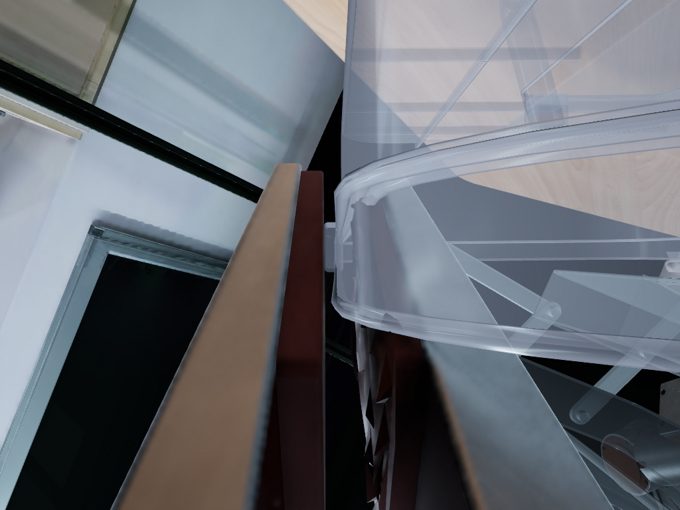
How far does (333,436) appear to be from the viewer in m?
1.912

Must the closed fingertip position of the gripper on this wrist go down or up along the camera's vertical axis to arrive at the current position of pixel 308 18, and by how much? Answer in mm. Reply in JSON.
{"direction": "up", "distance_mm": 182}

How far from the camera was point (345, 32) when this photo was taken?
1.342 ft

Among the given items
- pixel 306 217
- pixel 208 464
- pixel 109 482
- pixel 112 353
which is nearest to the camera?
pixel 208 464

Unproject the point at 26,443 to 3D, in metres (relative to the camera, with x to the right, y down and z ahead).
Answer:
(-0.808, 0.485, 1.364)

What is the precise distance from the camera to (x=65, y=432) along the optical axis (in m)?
1.461

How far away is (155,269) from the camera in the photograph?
152.8cm

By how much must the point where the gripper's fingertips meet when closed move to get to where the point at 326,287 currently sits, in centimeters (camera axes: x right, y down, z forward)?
(-4.1, 9.9, 152.4)

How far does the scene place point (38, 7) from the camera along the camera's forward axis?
108.9 centimetres

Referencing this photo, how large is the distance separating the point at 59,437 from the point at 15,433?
136 mm

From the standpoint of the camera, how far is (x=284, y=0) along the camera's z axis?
39.7 cm

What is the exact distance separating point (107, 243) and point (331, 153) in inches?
26.91

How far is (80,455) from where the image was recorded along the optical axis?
1522 mm

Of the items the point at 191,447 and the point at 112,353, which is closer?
the point at 191,447

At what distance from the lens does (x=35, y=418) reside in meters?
1.363

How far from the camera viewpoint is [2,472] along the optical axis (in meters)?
1.338

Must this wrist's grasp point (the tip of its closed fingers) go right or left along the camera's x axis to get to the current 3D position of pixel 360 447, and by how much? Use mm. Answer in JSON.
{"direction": "right", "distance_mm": 72}

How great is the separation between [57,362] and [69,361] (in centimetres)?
4.2

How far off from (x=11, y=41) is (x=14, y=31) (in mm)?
21

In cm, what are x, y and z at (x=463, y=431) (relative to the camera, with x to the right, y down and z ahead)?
(0.6, 0.9, 2.8)

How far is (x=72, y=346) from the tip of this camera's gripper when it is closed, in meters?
1.515

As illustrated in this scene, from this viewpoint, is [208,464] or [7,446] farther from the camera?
[7,446]

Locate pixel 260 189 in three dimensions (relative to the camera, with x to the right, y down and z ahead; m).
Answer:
(-0.193, -0.159, 1.291)

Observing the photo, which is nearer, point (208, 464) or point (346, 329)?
point (208, 464)

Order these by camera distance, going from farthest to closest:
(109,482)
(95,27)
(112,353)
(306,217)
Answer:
(109,482), (112,353), (95,27), (306,217)
